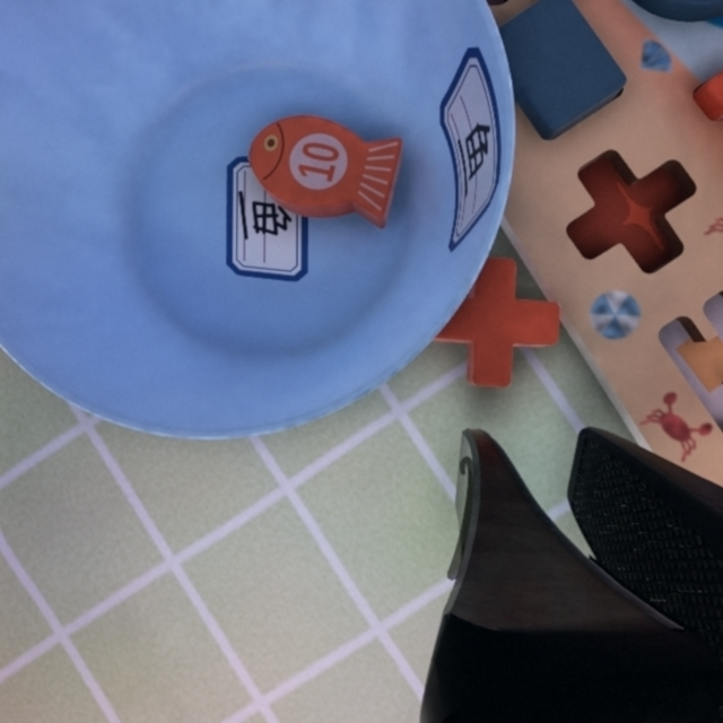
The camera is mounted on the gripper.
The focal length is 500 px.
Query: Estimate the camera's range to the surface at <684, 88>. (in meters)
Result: 0.133 m
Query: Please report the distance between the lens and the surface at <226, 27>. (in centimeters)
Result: 13.4 cm
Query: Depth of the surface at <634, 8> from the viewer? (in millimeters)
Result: 134 mm
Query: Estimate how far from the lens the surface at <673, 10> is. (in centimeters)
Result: 13.0 cm
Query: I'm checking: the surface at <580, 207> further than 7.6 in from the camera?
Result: nope
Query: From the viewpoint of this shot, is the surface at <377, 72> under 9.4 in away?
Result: yep
